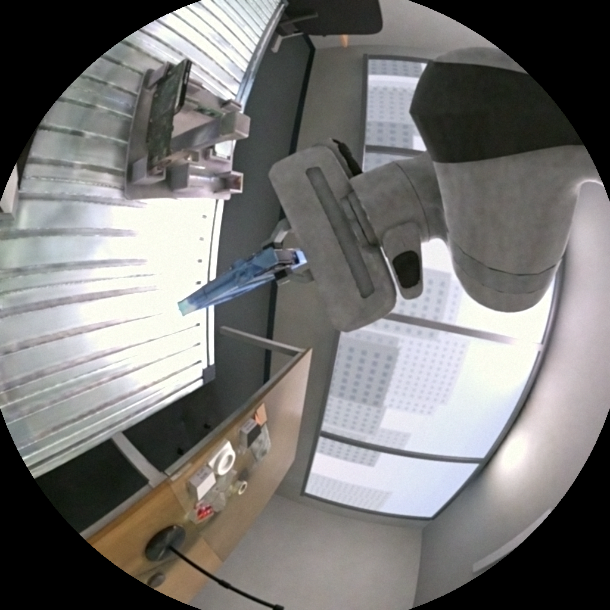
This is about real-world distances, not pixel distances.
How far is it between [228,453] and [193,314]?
0.56m

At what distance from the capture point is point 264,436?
3.089 ft

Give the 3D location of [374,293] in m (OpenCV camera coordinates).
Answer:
(0.066, -0.011, 0.205)

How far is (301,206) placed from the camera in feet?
0.68

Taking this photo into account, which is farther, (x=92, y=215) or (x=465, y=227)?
(x=92, y=215)

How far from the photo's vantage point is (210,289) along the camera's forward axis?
233 mm

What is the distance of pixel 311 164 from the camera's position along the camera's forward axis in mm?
193

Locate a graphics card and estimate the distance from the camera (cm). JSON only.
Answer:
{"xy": [161, 136], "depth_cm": 16.2}

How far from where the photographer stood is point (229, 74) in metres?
0.26

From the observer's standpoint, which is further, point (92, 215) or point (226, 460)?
point (226, 460)

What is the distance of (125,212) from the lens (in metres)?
0.21

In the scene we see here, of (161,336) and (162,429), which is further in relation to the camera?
(162,429)

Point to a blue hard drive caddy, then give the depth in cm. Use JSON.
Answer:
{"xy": [243, 270], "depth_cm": 21.1}

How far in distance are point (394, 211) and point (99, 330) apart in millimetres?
361

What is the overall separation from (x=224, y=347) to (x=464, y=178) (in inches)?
75.05

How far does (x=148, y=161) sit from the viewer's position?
17.5cm

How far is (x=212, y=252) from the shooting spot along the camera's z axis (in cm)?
38.9

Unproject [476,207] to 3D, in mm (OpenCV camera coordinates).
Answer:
(83, -47, 77)

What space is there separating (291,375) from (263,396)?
0.30 meters

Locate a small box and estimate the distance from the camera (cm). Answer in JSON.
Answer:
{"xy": [196, 488], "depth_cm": 45.0}
